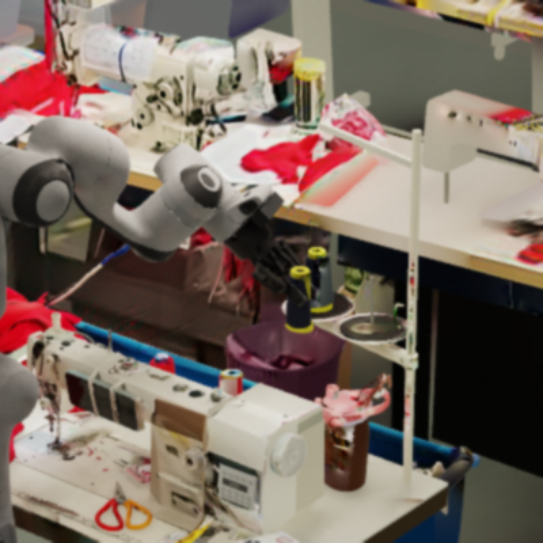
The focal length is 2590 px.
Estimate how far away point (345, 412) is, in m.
4.465
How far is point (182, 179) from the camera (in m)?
4.352
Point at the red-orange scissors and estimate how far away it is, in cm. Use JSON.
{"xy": [116, 502], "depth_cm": 448.2}
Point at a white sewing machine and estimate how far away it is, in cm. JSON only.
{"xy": [246, 456], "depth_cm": 431.7}
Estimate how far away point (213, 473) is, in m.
4.367
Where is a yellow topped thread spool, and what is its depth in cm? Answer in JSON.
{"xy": [302, 278], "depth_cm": 445.8}
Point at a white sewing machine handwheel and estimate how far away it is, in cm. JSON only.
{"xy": [293, 451], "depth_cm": 430.0}
